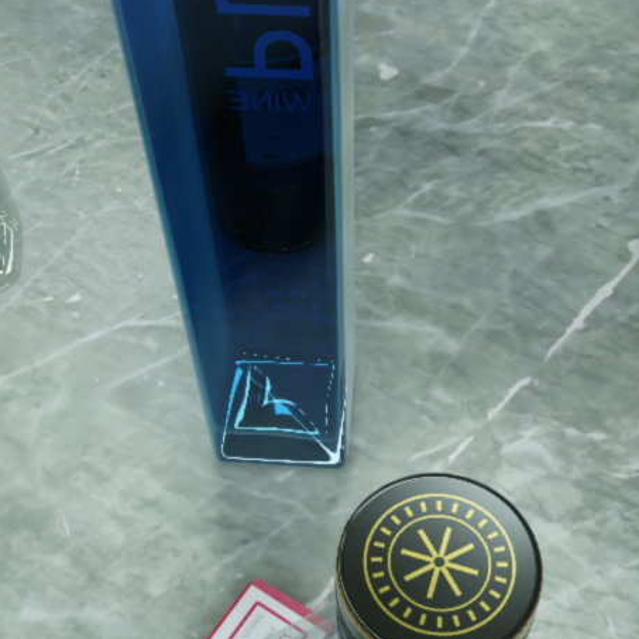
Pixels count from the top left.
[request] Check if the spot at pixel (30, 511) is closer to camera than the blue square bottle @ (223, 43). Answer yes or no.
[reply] no
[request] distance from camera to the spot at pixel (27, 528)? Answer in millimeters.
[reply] 457 millimeters
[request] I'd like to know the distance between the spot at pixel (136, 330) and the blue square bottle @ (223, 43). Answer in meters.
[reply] 0.254 meters
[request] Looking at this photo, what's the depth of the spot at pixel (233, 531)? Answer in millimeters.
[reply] 453 millimeters
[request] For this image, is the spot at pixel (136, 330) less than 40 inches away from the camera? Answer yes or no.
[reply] yes
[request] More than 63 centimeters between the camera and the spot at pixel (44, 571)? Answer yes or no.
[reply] no
